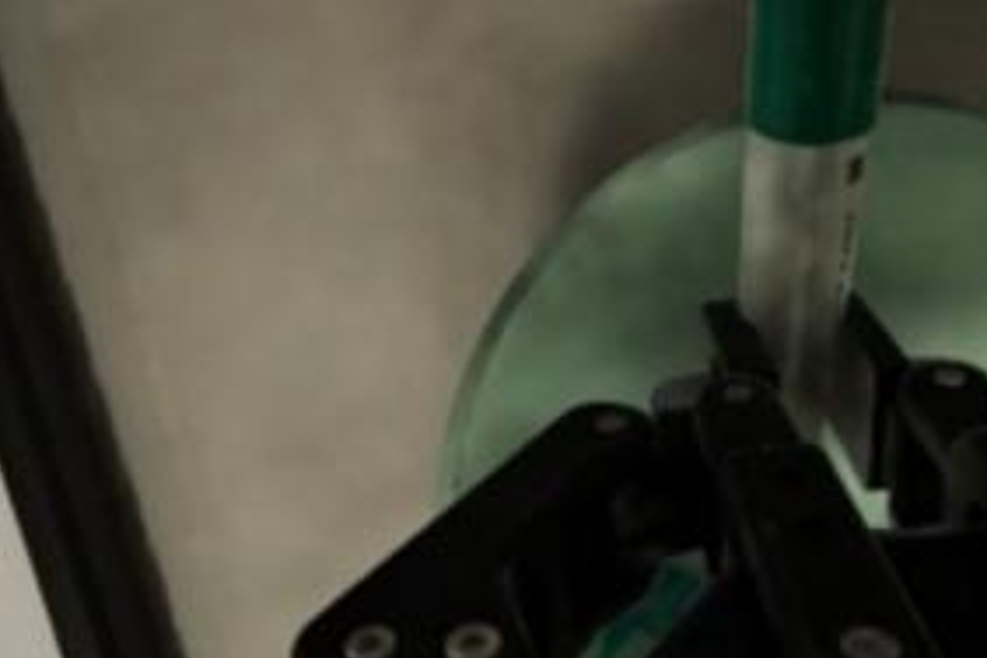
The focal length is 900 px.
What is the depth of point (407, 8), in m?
0.215
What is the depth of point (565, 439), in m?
0.117
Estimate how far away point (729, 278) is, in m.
0.206
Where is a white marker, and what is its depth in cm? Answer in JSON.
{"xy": [792, 243], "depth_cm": 14.0}
